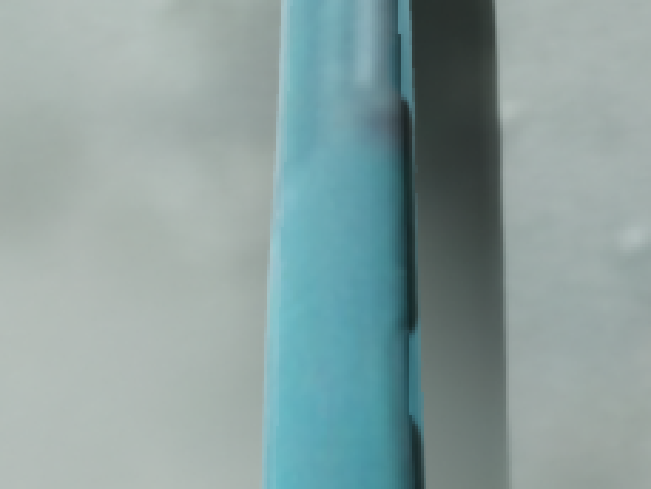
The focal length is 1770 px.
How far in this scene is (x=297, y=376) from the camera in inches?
9.03

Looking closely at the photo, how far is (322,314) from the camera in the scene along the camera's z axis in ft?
0.752

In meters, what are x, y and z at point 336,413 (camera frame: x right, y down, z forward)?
(0.001, 0.021, 0.226)

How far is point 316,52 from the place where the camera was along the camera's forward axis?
239mm

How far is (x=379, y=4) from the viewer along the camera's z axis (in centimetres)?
24.1

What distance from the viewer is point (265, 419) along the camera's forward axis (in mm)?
234

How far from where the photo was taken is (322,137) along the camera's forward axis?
0.235m

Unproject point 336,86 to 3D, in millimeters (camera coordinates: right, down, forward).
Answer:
(2, -21, 237)

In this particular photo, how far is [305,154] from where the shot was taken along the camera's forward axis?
23.6 cm

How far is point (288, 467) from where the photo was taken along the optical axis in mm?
227

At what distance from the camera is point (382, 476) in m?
0.223
